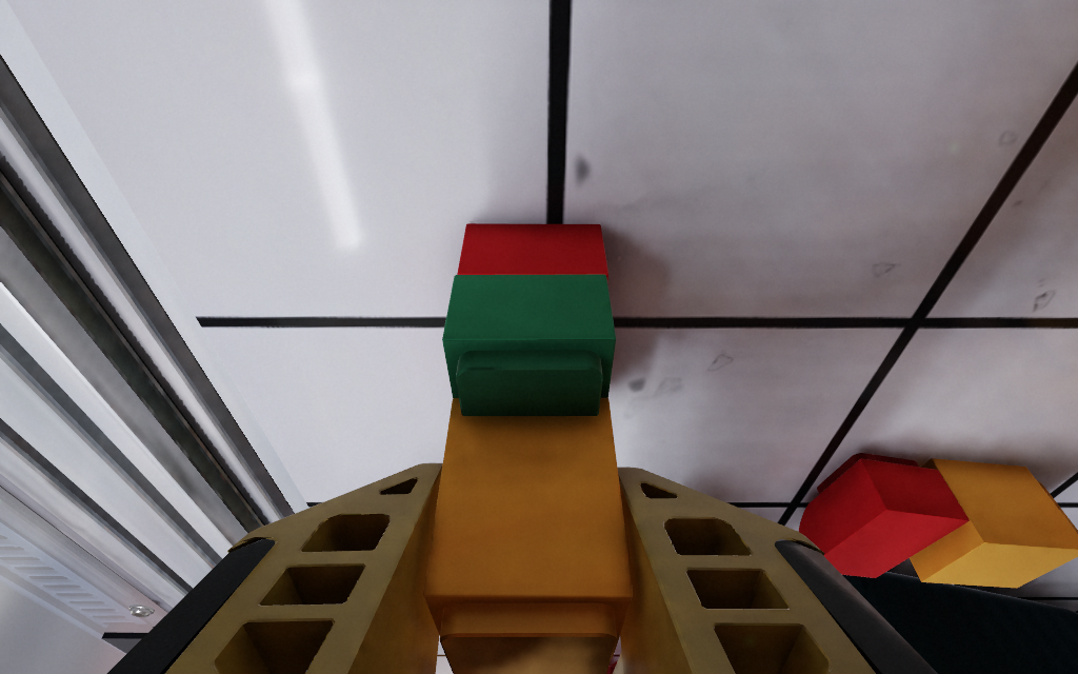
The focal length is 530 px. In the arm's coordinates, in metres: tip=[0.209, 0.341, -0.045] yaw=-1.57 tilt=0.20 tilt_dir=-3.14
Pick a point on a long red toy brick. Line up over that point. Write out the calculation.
Long red toy brick: pixel (485, 239)
Where the gripper would land: (531, 459)
Gap right in the picture ≈ -0.011 m
Gap up in the picture ≈ 0.031 m
Picture right, in the arm's axes = (cos(yaw), sin(yaw)) = (cos(-1.57), sin(-1.57)) = (0.001, -1.000)
Picture up, in the arm's axes = (-sin(yaw), cos(yaw)) = (1.000, 0.001)
Move = gap right · picture right + gap up · picture up = -0.011 · (0.001, -1.000) + 0.031 · (1.000, 0.001) = (0.031, 0.011) m
New position = tip + move = (0.209, 0.341) + (0.031, 0.011) = (0.240, 0.352) m
Distance to move = √(0.031² + 0.011²) = 0.033 m
Lined up before the move (within 0.02 m)? 0.033 ≥ 0.02, so no
